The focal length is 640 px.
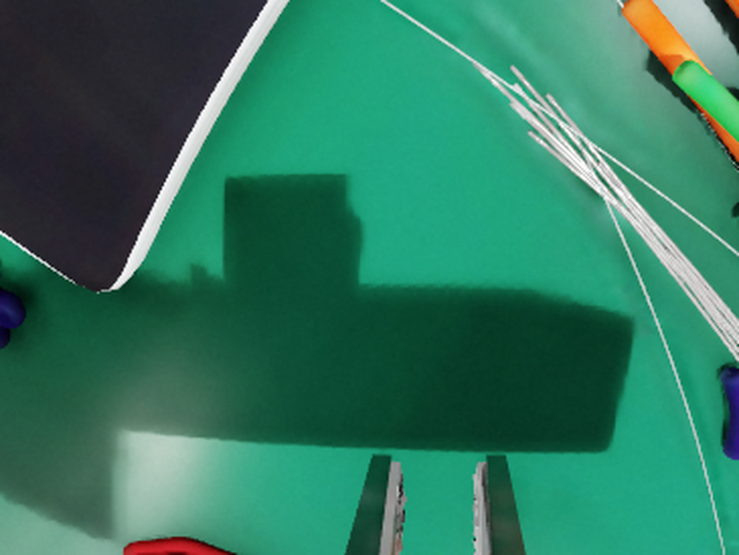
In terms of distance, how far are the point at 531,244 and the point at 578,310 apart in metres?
0.021

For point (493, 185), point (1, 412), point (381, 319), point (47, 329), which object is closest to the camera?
point (493, 185)

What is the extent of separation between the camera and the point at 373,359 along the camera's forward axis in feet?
0.524

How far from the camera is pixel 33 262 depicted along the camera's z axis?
16.2 centimetres

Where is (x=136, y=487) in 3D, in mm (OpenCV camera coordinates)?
(-82, 70, 203)

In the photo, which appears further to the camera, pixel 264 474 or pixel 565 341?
pixel 264 474

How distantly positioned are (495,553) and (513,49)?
0.097 m

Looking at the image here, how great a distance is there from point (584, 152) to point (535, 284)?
34 mm

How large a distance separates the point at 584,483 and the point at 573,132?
10.4cm

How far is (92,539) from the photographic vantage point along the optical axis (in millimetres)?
228

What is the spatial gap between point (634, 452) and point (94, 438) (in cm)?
16.9

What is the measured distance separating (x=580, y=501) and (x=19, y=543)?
241 millimetres

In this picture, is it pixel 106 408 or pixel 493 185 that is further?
pixel 106 408

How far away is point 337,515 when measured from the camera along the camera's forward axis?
193 mm

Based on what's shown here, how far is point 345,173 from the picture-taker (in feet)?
0.447

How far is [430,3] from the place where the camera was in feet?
0.380

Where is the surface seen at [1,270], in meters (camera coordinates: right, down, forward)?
(-0.108, -0.004, 0.166)

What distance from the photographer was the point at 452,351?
0.508 feet

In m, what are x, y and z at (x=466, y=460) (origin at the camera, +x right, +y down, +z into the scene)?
(0.027, 0.052, 0.173)

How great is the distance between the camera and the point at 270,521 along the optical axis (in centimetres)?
20.0

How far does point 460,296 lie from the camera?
0.147 metres

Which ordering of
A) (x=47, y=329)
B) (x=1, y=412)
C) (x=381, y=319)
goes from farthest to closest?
1. (x=1, y=412)
2. (x=47, y=329)
3. (x=381, y=319)

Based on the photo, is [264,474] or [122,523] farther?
[122,523]
